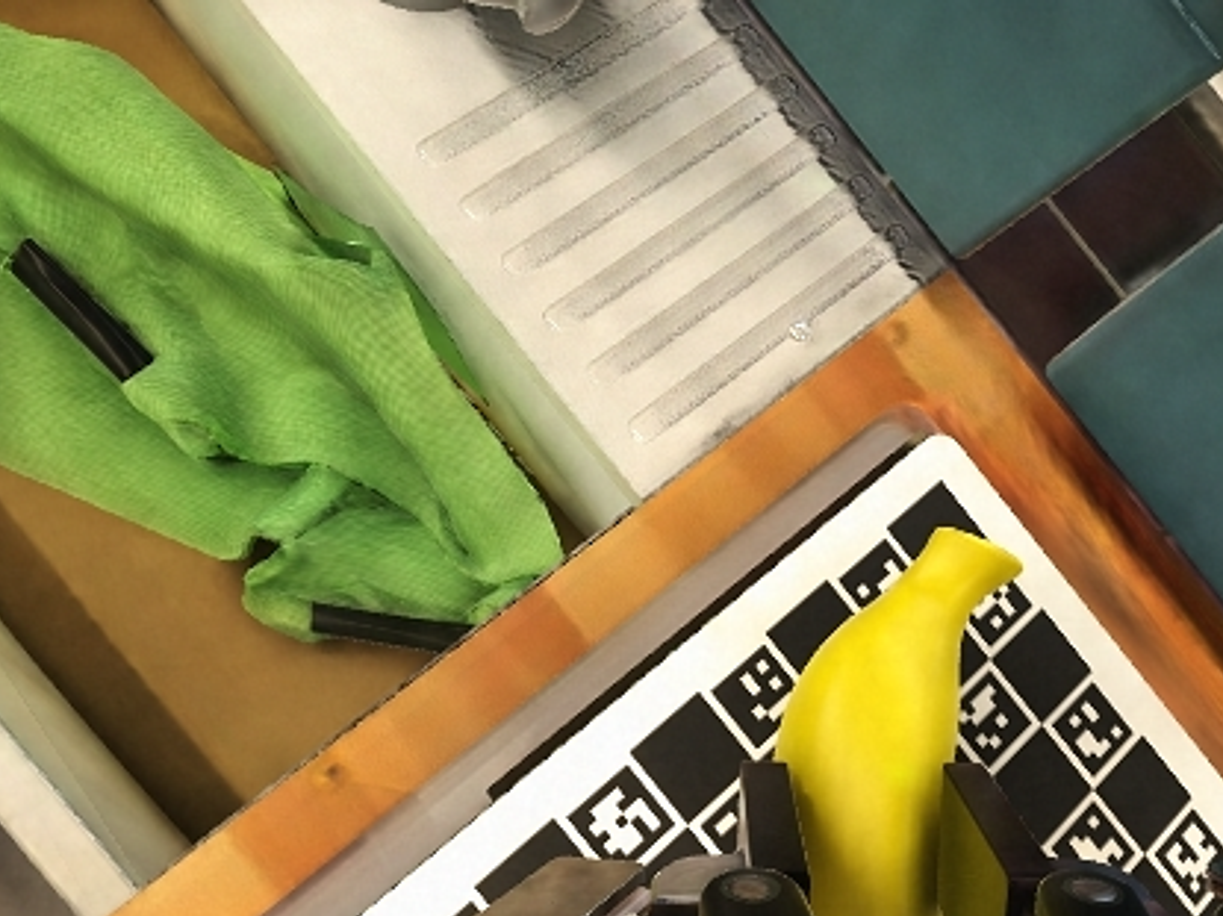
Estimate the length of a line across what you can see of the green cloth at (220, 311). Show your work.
Real size ≈ 12.6 cm
Edges: (103, 509), (297, 183)
Apparent size = √((297 - 103)² + (509 - 183)²) = 379 px
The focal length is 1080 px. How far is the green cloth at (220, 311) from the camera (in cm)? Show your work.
Depth = focal length × real size / apparent size = 1080 × 12.6 / 379 = 35.9 cm
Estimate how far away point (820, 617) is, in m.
0.246
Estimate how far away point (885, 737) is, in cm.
16.1
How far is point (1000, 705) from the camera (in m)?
0.255
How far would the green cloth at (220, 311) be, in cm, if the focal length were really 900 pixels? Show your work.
Depth = focal length × real size / apparent size = 900 × 12.6 / 379 = 29.9 cm
